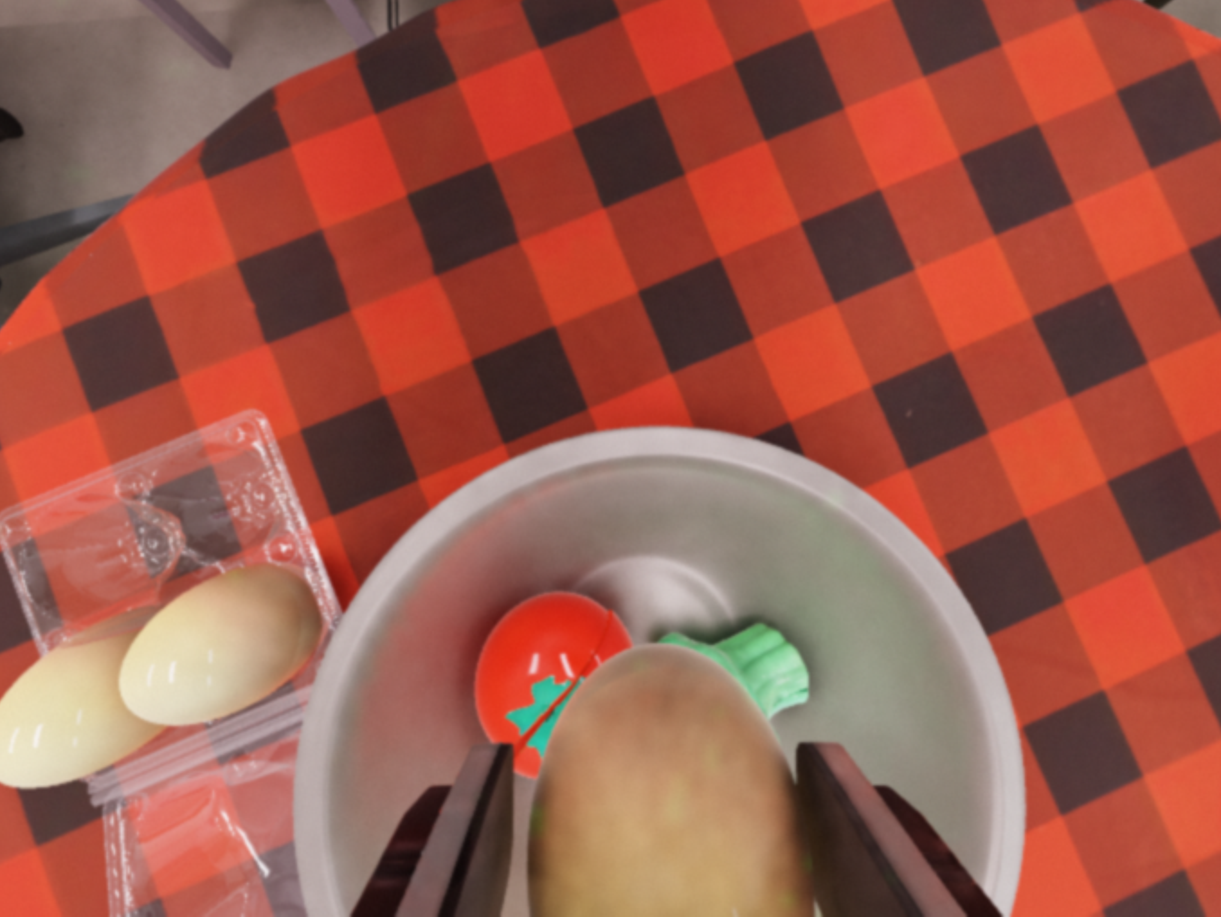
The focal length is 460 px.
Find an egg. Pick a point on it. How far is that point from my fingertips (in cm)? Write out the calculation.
Where the fingertips would meet: pixel (652, 782), depth ≈ 8.1 cm
Egg: pixel (278, 620), depth ≈ 15.3 cm
Ahead = object depth - fingertip depth = 15.3 - 8.1 = 7.2 cm
Right of the fingertips ≈ -12.0 cm
Down from the fingertips ≈ 0.6 cm
Distance = √(ahead² + right² + down²) = √(7.2² + (-12.0)² + 0.6²) = 14.0 cm
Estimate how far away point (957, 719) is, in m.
0.131
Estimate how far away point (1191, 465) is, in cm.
20.4
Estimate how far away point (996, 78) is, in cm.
21.2
